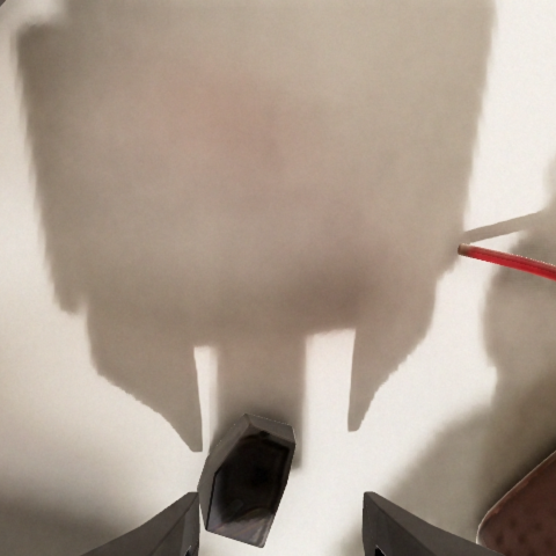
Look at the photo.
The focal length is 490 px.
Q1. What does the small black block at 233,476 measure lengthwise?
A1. Estimated 0.039 m.

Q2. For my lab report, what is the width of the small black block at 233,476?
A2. My estimate is 0.025 m.

